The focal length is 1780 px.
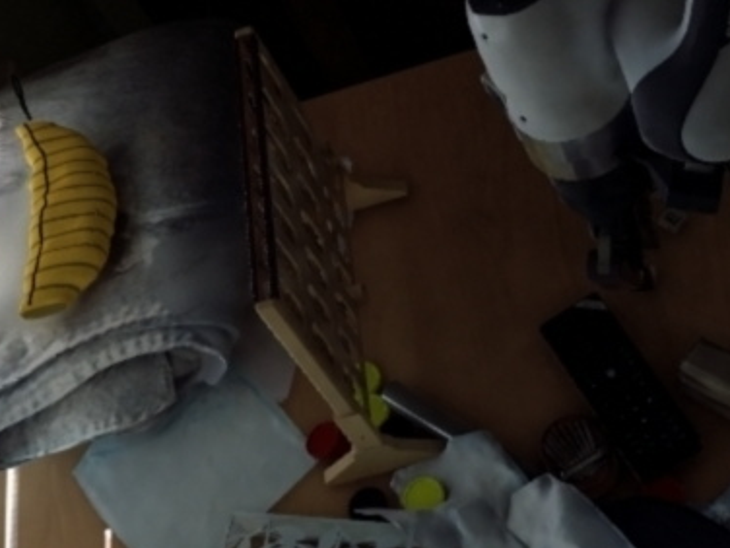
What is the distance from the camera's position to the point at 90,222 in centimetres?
145.2

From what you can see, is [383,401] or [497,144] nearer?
[383,401]

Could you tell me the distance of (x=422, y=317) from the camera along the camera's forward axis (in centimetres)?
146.0

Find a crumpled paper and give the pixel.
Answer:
(478,475)

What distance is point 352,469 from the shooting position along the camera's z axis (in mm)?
1387

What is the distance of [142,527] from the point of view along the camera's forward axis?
1.44 metres

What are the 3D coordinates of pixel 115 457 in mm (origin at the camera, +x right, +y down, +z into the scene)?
(-206, 152, 1490)

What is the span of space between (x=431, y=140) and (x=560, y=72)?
1.391 ft

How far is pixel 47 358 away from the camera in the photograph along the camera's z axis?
145.0 cm

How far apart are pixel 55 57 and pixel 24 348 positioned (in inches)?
27.13

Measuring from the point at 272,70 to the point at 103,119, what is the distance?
0.26 meters

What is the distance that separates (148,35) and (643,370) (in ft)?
1.95

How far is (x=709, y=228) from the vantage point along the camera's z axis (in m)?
1.41

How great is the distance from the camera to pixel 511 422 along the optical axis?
1.38 meters

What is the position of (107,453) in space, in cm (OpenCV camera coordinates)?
(-21.4, 14.9, 149.5)

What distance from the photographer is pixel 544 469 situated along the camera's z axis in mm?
1348

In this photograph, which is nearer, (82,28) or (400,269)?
(400,269)
